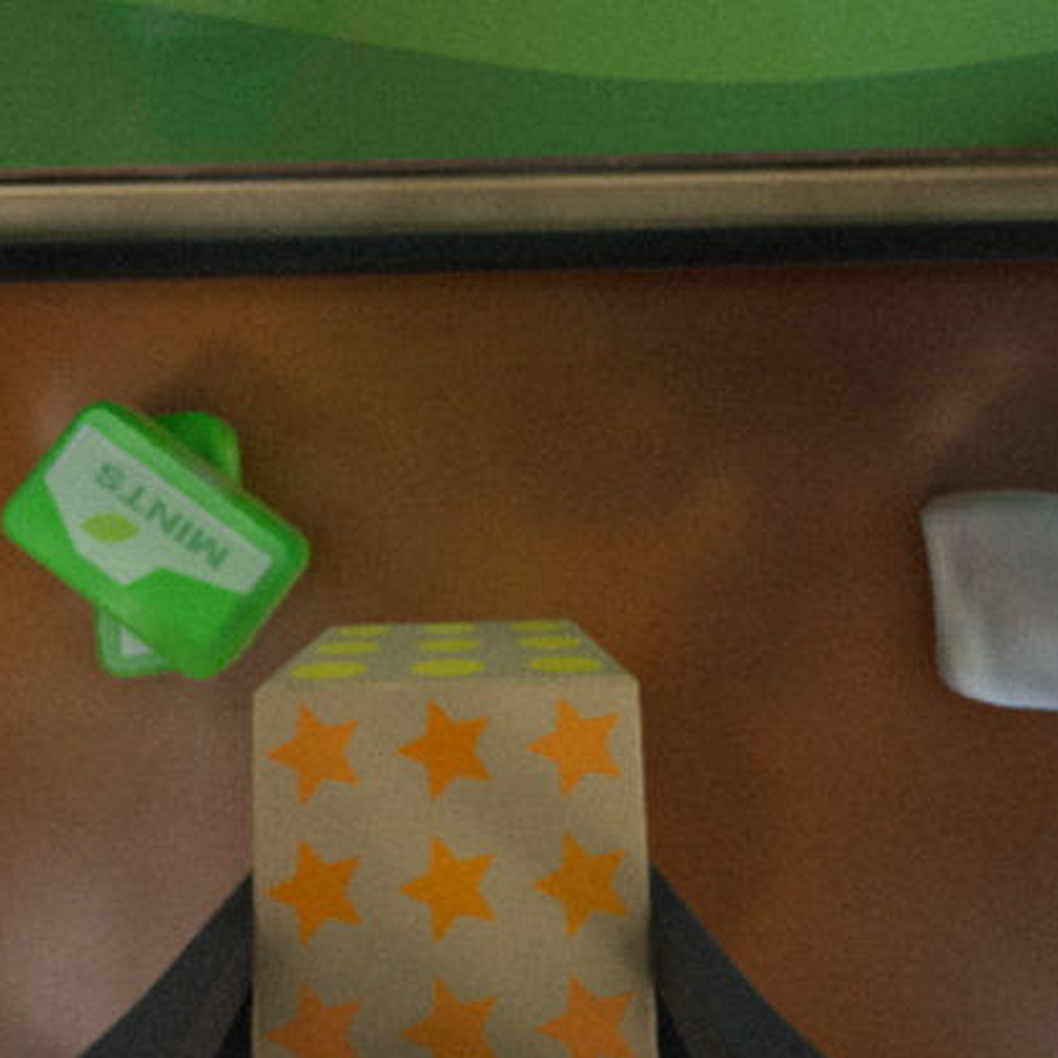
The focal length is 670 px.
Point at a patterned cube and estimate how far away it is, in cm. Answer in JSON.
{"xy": [499, 839], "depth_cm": 9.2}
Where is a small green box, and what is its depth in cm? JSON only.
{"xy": [208, 532], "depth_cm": 20.4}
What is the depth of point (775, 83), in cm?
18.7
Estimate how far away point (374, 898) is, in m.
0.091
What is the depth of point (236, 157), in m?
0.211
